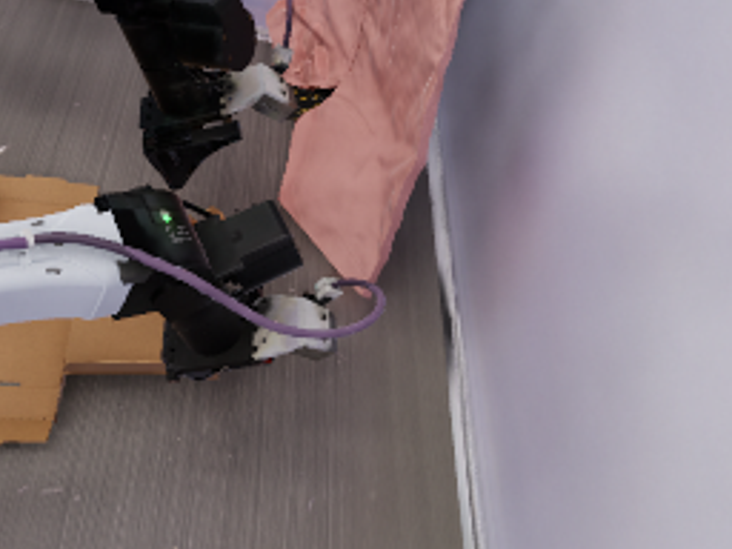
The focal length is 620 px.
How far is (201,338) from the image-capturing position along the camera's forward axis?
0.524 meters

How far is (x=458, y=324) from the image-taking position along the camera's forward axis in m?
0.883

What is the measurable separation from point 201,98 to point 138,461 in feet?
1.241

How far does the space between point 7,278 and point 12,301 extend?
18 millimetres

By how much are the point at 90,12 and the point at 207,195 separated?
386 mm

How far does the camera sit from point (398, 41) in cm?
69.0

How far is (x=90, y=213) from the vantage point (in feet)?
1.261

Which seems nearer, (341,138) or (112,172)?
(112,172)

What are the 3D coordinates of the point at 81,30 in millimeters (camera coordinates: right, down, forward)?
(-438, -378, 899)

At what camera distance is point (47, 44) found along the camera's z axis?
866 millimetres

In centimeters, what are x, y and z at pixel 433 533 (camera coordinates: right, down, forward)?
(7.2, 27.8, 71.0)

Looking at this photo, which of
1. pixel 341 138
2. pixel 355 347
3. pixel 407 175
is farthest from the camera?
pixel 341 138

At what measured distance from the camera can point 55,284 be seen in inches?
13.97

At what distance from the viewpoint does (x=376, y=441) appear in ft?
2.423

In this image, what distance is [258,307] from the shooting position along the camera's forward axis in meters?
0.578

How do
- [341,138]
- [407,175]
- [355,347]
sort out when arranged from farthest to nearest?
[341,138] > [355,347] > [407,175]

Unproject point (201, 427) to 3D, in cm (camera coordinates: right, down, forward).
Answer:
(-18.1, 16.3, 68.5)

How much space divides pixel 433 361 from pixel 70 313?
0.512 meters

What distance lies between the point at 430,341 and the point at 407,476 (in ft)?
0.570

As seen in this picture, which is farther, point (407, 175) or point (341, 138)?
point (341, 138)

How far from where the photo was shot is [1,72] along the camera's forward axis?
820mm

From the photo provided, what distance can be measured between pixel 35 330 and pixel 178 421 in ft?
0.619
